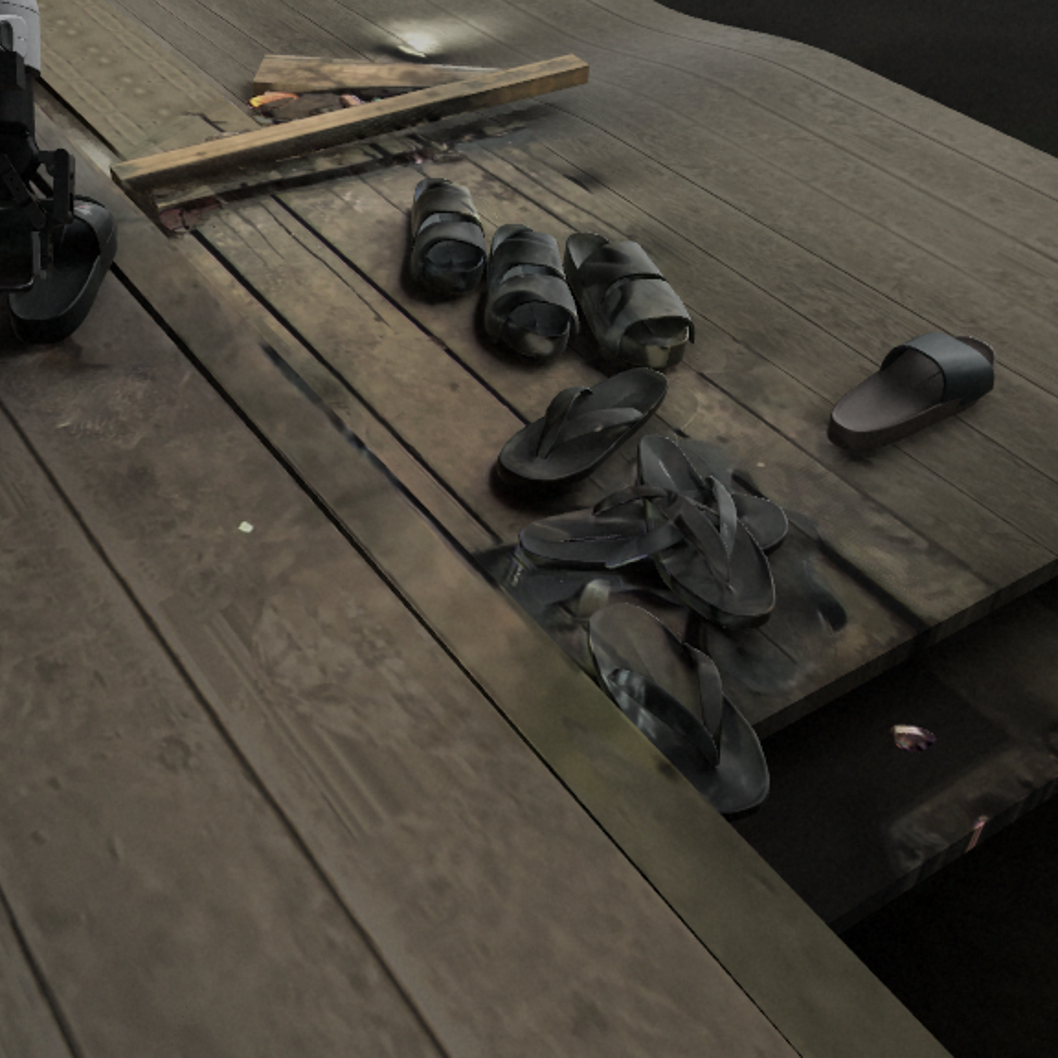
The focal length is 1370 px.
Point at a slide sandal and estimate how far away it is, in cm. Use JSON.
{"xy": [889, 403], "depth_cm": 146.3}
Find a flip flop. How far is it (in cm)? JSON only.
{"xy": [741, 597], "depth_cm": 122.7}
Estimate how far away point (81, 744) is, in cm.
89.5
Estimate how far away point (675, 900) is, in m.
0.804
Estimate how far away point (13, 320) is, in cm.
123.2
